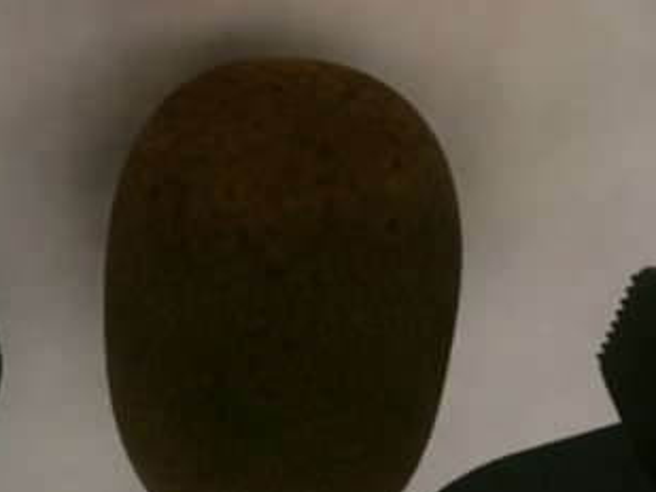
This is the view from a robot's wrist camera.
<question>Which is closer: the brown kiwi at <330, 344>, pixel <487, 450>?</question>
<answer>the brown kiwi at <330, 344></answer>
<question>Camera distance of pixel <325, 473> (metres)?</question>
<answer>roughly 0.08 metres</answer>
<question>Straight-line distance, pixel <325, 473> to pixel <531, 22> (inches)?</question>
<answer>roughly 3 inches</answer>
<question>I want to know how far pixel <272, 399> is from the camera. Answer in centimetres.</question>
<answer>roughly 8 centimetres</answer>
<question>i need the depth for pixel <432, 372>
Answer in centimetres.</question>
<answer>roughly 9 centimetres</answer>
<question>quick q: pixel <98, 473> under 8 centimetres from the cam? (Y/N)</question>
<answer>N</answer>
